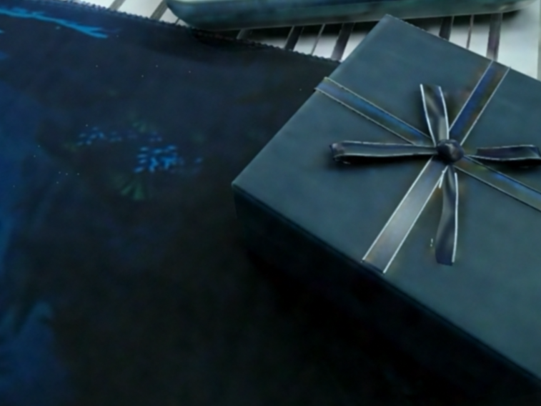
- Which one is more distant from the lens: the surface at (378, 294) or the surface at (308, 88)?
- The surface at (308, 88)
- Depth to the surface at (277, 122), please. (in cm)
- 31.7 cm
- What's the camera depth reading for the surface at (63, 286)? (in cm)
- 25.4 cm
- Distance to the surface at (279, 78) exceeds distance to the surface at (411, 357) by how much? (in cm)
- 11.3 cm
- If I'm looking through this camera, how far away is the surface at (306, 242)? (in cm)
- 19.5 cm
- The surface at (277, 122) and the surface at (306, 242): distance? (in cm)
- 14.4 cm
